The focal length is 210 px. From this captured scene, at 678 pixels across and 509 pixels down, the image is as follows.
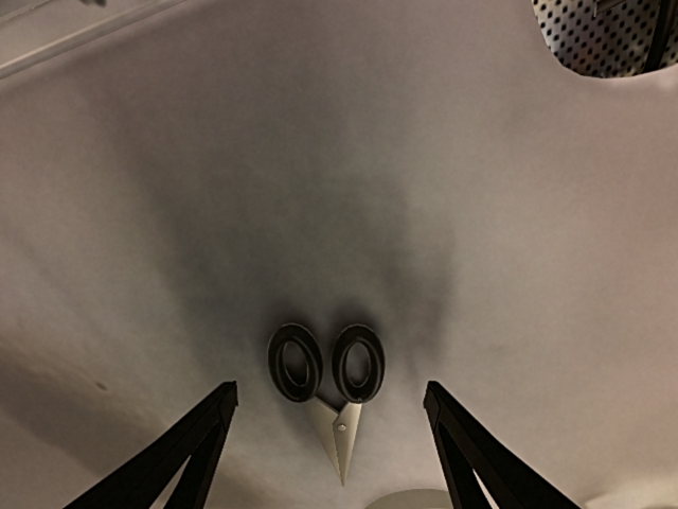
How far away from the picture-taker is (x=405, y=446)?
6.14 inches

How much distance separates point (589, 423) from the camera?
0.146 m

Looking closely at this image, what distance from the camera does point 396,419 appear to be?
0.145m

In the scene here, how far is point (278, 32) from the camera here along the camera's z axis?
7.3 cm

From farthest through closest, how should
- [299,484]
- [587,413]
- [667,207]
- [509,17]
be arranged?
[299,484]
[587,413]
[667,207]
[509,17]

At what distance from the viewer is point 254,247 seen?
101 mm

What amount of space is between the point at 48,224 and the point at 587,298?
26.5cm

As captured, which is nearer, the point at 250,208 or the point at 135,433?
the point at 250,208

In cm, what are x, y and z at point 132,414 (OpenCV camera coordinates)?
(-13.9, 10.8, 14.3)

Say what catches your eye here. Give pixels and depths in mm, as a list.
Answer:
- scissors (333, 431): 141 mm

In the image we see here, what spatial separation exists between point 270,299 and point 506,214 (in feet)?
0.392

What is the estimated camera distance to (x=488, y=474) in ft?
0.202

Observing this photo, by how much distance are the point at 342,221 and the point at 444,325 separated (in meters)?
0.081

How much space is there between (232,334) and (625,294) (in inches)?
8.25

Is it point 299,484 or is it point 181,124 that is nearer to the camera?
point 181,124

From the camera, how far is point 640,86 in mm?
78

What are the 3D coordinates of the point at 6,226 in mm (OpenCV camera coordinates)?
(-152, -13, 97)

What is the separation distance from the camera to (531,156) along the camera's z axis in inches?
3.40
